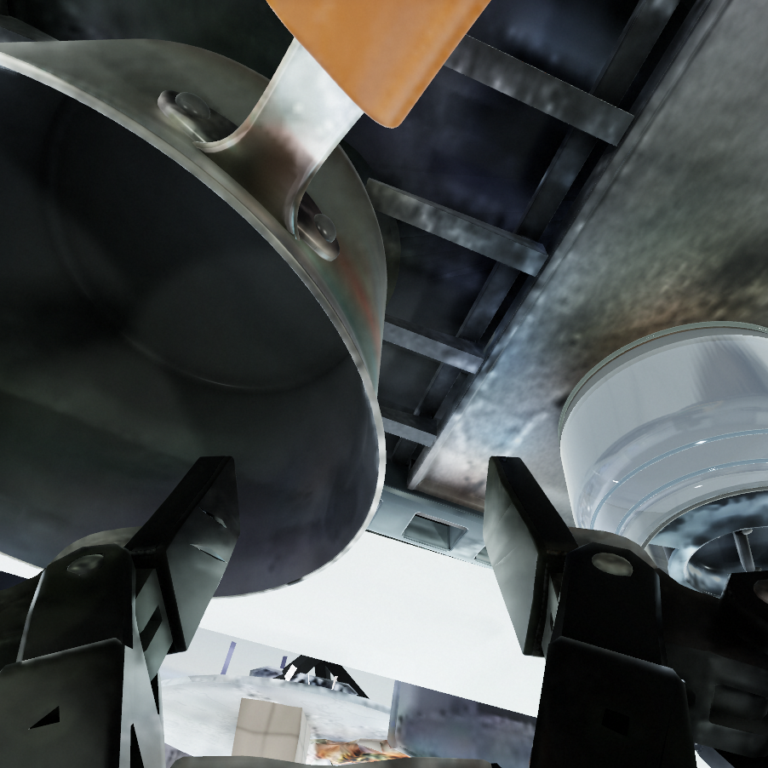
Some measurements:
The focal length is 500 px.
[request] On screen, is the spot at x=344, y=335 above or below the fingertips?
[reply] above
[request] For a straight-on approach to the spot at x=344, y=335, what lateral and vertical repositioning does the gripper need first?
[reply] left: 4 millimeters / up: 35 millimeters
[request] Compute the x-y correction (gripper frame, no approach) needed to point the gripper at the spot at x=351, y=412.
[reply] left: 8 millimeters / down: 15 millimeters
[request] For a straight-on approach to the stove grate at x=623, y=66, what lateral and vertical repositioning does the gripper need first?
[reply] right: 98 millimeters / up: 117 millimeters
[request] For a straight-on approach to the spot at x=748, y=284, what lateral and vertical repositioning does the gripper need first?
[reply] right: 171 millimeters / up: 36 millimeters
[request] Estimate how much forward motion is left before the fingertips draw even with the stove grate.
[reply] 124 millimeters
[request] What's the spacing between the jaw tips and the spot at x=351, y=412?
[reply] 102 millimeters
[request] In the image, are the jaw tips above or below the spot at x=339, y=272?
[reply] below
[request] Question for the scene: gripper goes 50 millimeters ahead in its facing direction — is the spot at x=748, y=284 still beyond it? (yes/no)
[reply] yes
